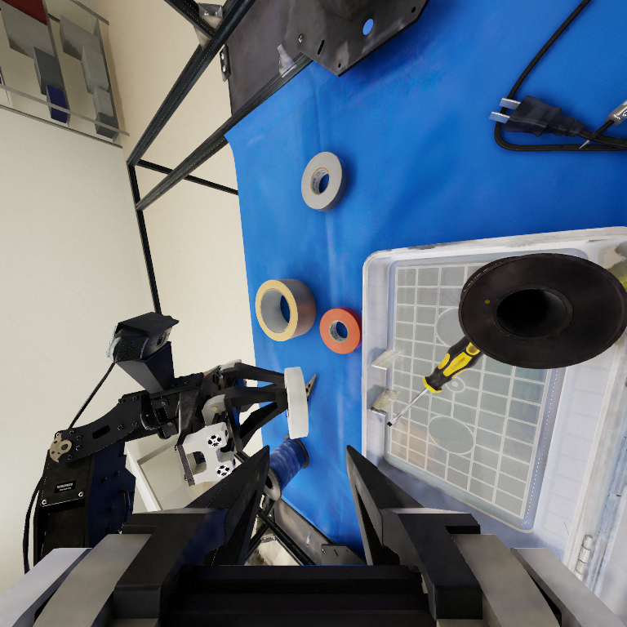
**Please tell me the depth of the point at [253, 2] as seen from the camera. (Unit: inches)**
It's 13.2 inches away.

**Please tell me the depth of the wide tape roll at [291, 291] as seen from the camera. (Unit: inches)**
It's 13.1 inches away.

**Please tell me the depth of the white tape roll at [298, 399] as seen from the camera. (Unit: inches)**
It's 7.9 inches away.

**Please tell me the depth of the gray tape roll at [333, 162] as seen from the camera. (Unit: inches)**
It's 11.0 inches away.

**Please tell me the depth of the point at [476, 353] as seen from the camera. (Unit: inches)**
It's 8.2 inches away.

**Please tell me the depth of the red tape roll at [356, 333] as seen from the camera. (Unit: inches)**
It's 12.0 inches away.

**More than 3.4 inches between the camera and the point at [588, 250]?**
Yes

